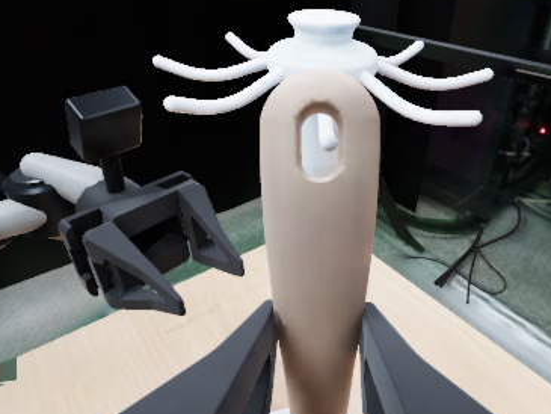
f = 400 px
Say how far the white utensil stand at pixel (x=334, y=44) is from the beige slotted skimmer at pixel (x=310, y=275). [millimetres]

77

What distance separates the beige slotted skimmer at pixel (x=310, y=275) from the camera, in millimetres?

92

Distance of the spot at (x=6, y=401) from the lens, in millimetres?

505

Out of the white utensil stand at pixel (x=334, y=44) and the spot at (x=165, y=17), which one is the farther away?

spot at (x=165, y=17)

